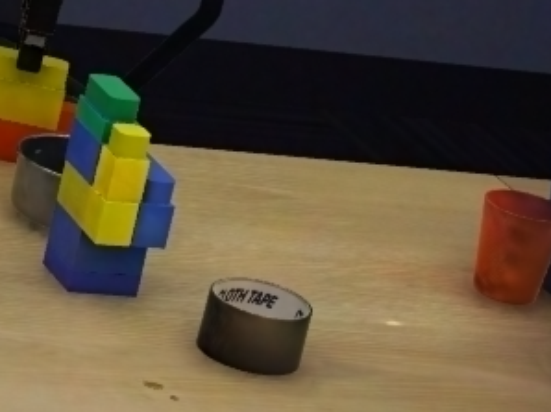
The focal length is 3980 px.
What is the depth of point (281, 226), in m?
3.580
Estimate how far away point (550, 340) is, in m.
3.440
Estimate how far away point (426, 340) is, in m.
3.370
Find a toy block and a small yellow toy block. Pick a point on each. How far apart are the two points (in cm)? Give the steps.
Toy block: at (80, 278), depth ≈ 329.1 cm
Small yellow toy block: at (132, 169), depth ≈ 323.5 cm
Gap across the image ≈ 10.1 cm
Depth gap = 329.1 − 323.5 = 5.6 cm
Total distance = √(gap across the image² + depth gap²) = √(10.1² + 5.6²) = 11.5 cm
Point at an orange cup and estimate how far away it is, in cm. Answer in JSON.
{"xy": [522, 246], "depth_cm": 348.2}
